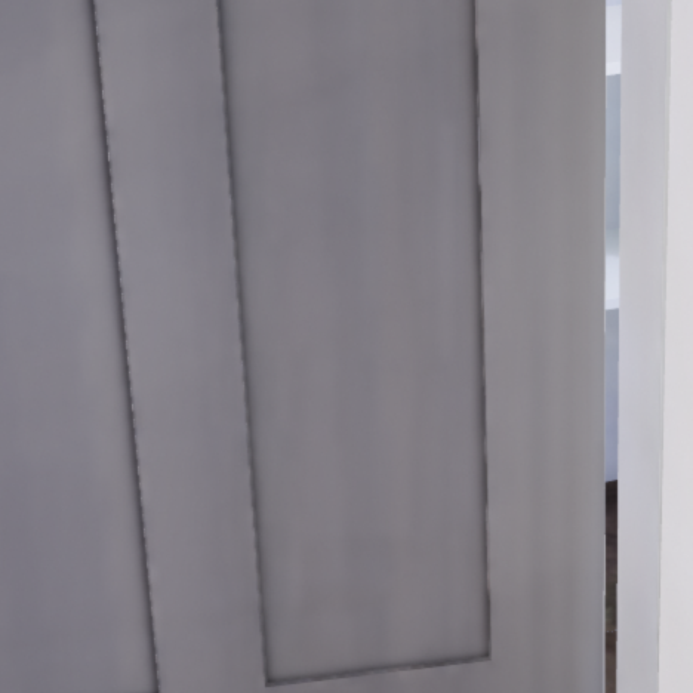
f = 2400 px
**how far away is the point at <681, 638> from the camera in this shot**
1.87m.

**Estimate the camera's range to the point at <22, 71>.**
2.01m.

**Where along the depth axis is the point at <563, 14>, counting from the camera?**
2.05m.

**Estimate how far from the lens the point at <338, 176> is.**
2.09m.

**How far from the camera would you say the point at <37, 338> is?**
2.11m.

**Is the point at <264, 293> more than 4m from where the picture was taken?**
No.

